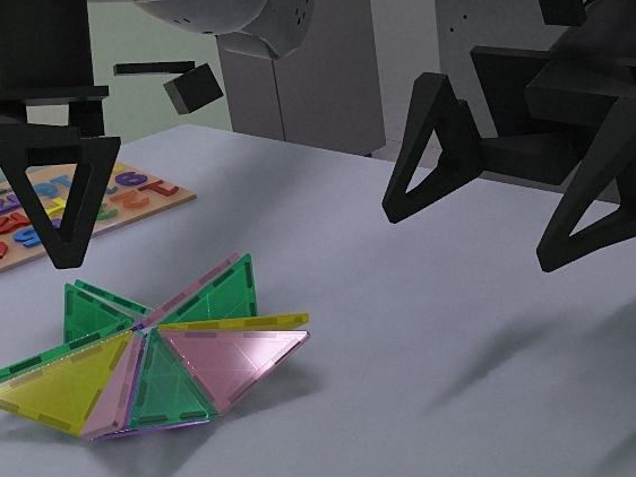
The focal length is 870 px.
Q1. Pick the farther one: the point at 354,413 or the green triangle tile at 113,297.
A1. The green triangle tile at 113,297 is deeper.

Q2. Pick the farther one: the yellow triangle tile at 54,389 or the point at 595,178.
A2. The yellow triangle tile at 54,389 is deeper.

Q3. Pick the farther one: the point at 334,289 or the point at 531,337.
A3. The point at 334,289 is deeper.

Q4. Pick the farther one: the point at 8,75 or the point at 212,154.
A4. The point at 212,154 is deeper.

